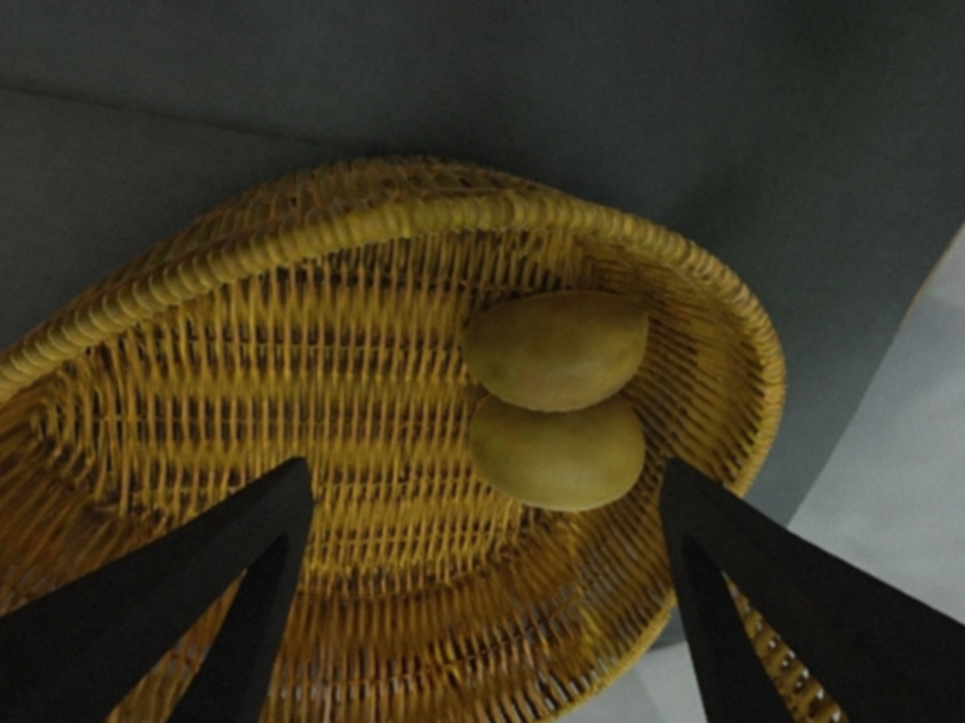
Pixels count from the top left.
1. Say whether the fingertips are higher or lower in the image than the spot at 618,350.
lower
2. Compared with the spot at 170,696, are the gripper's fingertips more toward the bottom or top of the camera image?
top
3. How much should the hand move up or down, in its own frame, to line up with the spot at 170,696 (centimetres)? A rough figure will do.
13 down
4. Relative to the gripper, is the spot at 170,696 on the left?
yes
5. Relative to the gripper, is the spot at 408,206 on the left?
yes
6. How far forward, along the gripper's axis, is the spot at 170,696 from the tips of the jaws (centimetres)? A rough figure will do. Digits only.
3
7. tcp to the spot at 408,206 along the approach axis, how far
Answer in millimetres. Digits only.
17
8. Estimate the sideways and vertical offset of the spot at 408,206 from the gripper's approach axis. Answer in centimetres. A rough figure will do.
1 left / 5 up
